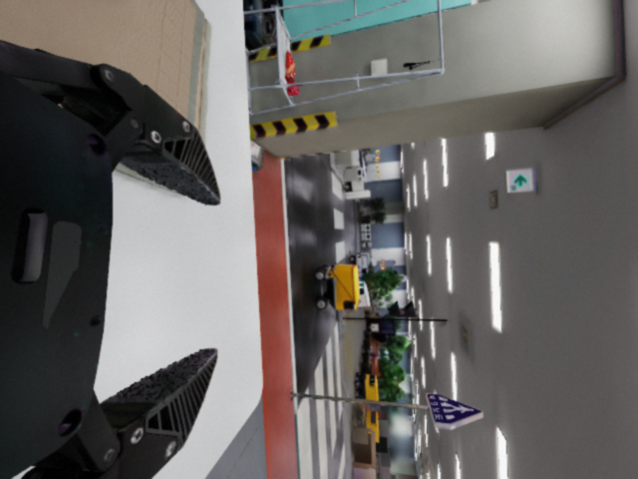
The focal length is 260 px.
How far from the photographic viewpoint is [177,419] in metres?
0.117

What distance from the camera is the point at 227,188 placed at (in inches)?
20.19

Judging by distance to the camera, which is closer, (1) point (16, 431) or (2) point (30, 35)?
(1) point (16, 431)

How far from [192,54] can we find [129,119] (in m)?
0.432

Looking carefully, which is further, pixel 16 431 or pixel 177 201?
pixel 177 201

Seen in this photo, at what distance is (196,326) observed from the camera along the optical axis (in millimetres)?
411

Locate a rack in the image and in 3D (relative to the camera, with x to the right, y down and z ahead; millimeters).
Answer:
[280,80], at (-270, -1118, 1824)

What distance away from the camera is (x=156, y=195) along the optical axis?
347 millimetres

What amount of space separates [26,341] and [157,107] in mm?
97

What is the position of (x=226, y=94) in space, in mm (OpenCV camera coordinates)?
(-187, -293, 525)

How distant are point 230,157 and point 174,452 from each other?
1.651ft

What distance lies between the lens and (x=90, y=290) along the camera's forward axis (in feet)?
0.218

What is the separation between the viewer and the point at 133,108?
9.9 centimetres

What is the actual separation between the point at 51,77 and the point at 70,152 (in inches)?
1.31

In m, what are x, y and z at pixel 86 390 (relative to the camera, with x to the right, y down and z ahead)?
(-0.058, 0.038, 0.065)

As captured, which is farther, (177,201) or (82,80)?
(177,201)

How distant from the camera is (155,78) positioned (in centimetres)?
34.3

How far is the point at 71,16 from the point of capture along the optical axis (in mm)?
248
